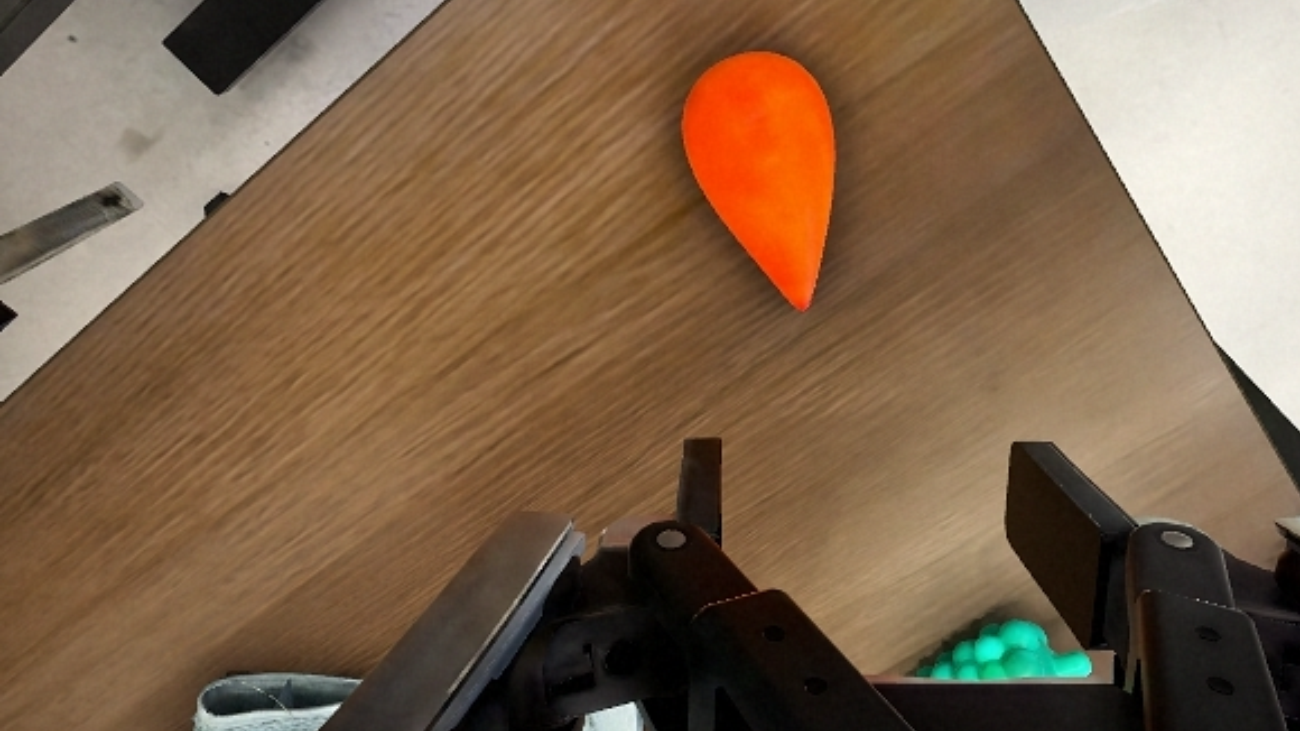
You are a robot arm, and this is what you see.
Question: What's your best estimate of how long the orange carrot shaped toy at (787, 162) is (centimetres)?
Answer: 5.8 cm

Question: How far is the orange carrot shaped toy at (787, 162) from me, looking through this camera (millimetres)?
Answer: 212 mm

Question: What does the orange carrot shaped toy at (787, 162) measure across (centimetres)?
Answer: 3.7 cm

